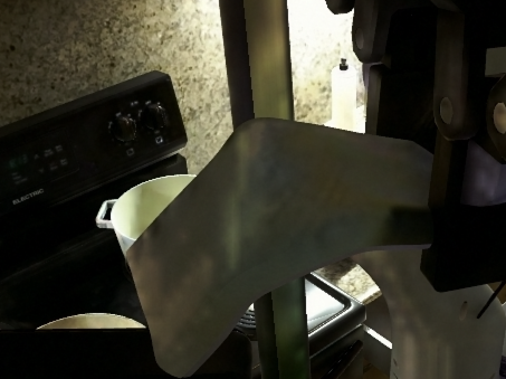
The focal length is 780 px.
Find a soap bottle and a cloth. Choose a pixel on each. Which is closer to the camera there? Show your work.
Soap bottle: pixel (342, 84), depth ≈ 199.9 cm
Cloth: pixel (189, 254), depth ≈ 18.5 cm
Comparison: 18.5 < 199.9
Closer to the camera: cloth
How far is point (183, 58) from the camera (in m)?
1.766
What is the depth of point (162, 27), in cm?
169.5
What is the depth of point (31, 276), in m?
1.583
